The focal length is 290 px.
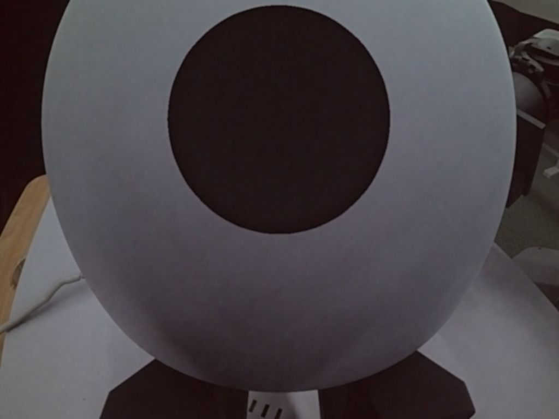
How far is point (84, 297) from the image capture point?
206 mm

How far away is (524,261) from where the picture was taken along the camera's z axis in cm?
49.9

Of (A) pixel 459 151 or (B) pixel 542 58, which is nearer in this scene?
(A) pixel 459 151

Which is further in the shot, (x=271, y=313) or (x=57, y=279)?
(x=57, y=279)

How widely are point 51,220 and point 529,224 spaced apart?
182.9cm

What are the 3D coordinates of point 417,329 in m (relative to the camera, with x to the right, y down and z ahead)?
(0.015, 0.013, 0.027)

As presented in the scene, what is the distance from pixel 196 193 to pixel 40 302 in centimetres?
27.0

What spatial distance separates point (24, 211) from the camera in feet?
1.069

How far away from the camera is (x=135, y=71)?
15 millimetres

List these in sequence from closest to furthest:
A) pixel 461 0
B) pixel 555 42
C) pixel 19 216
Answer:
1. pixel 461 0
2. pixel 555 42
3. pixel 19 216

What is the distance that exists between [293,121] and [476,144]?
0.014m

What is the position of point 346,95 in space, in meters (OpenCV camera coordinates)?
(0.004, -0.007, 0.017)

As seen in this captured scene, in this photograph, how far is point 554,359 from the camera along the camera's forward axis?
0.470 ft

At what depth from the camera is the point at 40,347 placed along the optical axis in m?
0.161

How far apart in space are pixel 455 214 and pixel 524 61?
0.825 ft

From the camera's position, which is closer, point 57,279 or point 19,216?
point 57,279

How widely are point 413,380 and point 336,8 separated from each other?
0.055m

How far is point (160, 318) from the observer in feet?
0.079

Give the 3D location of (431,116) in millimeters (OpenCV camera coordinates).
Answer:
(10, -6, 16)

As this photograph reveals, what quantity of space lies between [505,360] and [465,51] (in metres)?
0.251

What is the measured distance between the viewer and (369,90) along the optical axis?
0.017m

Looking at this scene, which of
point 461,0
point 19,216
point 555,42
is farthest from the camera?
point 19,216

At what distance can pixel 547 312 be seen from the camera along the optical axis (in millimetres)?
180
